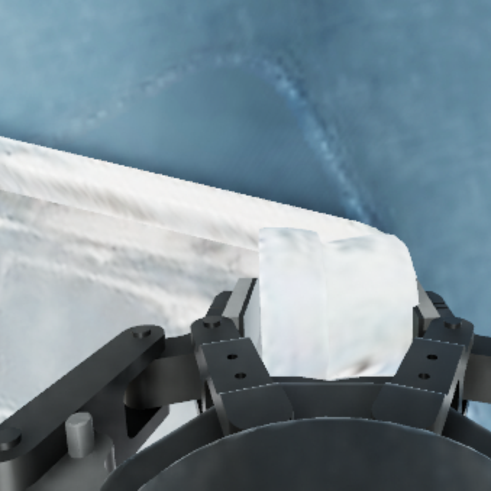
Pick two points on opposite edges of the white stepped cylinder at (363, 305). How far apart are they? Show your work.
Real size ≈ 2.8 cm
Edge pixels: (327, 308), (418, 303)
Size in the image = √((418 - 327)² + (308 - 303)²) = 91 px
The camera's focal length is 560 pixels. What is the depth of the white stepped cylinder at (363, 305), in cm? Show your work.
Depth = focal length × real size / size in the image = 560 × 2.8 / 91 = 17.2 cm
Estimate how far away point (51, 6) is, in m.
0.28
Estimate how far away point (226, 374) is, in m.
0.12
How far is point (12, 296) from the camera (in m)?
0.28
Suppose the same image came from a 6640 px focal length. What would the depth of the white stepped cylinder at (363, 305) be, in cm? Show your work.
Depth = focal length × real size / size in the image = 6640 × 2.8 / 91 = 204.3 cm
